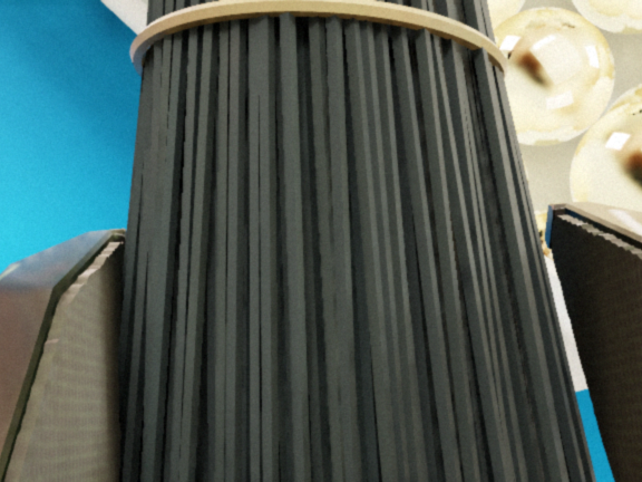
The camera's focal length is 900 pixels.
Depth of the spot at (638, 189) from the viewer? Answer in cm.
Answer:
16.7 cm
Depth of the spot at (284, 464) from the viewer? Answer in cm.
Answer:
8.7 cm
Depth of the spot at (178, 316) from the viewer? Answer in cm.
Answer:
8.9 cm
Depth of the spot at (446, 181) from the viewer? Answer in cm.
Answer:
8.9 cm
